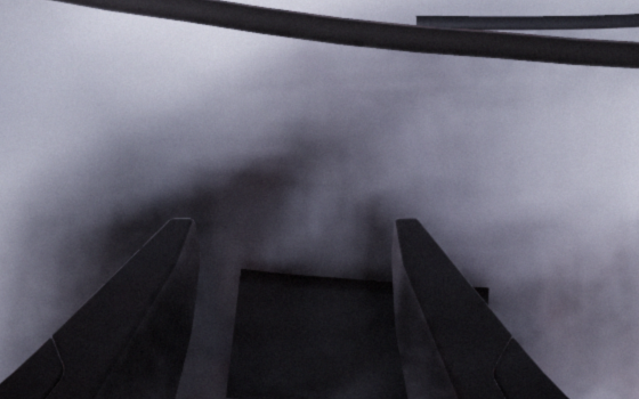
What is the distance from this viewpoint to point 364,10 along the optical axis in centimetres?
14.8

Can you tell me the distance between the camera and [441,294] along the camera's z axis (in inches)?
3.66

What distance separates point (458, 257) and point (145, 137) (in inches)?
3.12

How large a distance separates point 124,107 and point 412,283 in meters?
0.09

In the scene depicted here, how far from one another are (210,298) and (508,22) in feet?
0.31

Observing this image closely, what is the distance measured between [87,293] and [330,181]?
0.06 meters

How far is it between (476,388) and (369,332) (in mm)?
69

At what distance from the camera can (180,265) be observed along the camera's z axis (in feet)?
0.34

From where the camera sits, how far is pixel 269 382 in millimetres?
145

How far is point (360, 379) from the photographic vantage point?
0.14 m

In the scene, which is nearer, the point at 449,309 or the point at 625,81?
the point at 449,309

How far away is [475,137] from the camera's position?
5.84 inches

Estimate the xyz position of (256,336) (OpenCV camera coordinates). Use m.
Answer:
(-0.015, 0.032, 0.146)

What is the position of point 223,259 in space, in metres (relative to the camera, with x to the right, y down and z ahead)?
(-0.023, 0.014, 0.148)

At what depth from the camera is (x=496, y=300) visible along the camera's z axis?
0.483 feet

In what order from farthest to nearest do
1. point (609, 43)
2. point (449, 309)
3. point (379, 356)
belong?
1. point (379, 356)
2. point (449, 309)
3. point (609, 43)

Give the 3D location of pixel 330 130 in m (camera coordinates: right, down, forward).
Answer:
(0.003, -0.016, 0.148)

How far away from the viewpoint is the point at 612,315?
0.488 ft

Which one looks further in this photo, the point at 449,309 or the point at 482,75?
the point at 482,75

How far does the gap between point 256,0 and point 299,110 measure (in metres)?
0.03

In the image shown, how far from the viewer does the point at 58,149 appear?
155 millimetres

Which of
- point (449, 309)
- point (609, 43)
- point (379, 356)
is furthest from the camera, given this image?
point (379, 356)

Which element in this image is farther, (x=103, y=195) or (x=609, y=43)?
(x=103, y=195)
